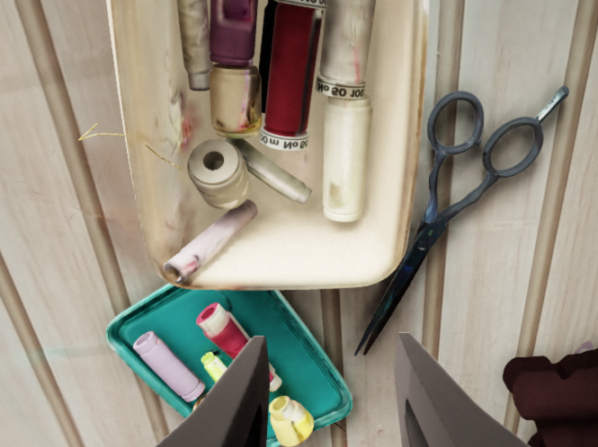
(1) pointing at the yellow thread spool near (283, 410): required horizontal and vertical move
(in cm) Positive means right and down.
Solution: -2.4, 13.4
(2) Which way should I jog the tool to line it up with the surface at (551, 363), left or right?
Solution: right
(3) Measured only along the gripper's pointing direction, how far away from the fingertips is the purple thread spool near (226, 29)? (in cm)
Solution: 11.0
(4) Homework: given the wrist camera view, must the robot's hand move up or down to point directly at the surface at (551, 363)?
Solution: down
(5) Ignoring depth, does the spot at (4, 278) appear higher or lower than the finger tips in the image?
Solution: Higher.
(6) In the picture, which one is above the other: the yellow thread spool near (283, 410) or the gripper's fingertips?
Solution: The gripper's fingertips.
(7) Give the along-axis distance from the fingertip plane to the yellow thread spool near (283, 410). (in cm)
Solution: 8.9
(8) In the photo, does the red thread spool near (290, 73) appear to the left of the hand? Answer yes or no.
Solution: Yes.
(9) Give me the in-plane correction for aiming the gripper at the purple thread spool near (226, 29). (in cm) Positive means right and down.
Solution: -3.7, -5.7
